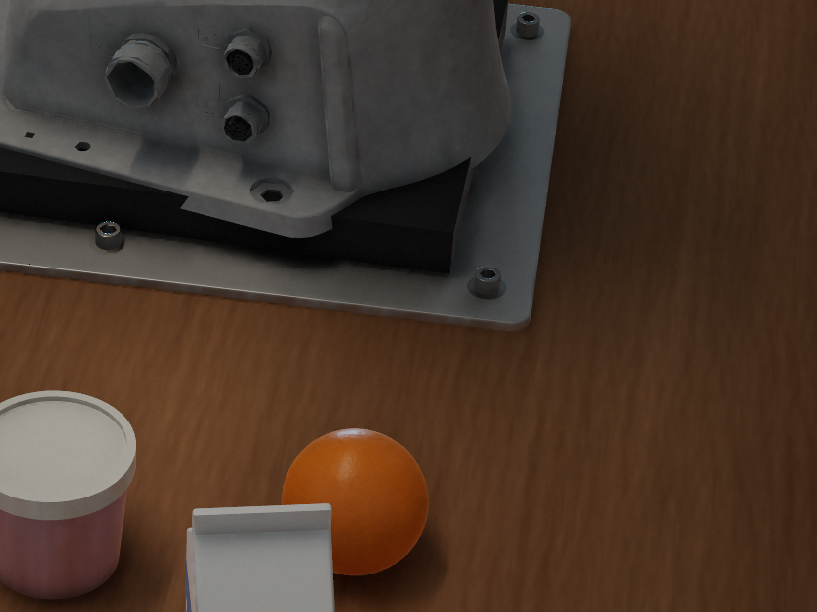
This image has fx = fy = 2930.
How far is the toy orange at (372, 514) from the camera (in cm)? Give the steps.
Actual size ~ 4.9 cm
Edge pixels: (316, 440), (404, 556)
Apparent size = sqrt((404 - 316)**2 + (556 - 440)**2) = 146 px
Depth = focal length * actual size / apparent size = 2930 * 4.9 / 146 = 98.3 cm
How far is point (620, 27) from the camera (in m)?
1.27
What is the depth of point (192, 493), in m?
1.03
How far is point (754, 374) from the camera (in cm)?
109.0
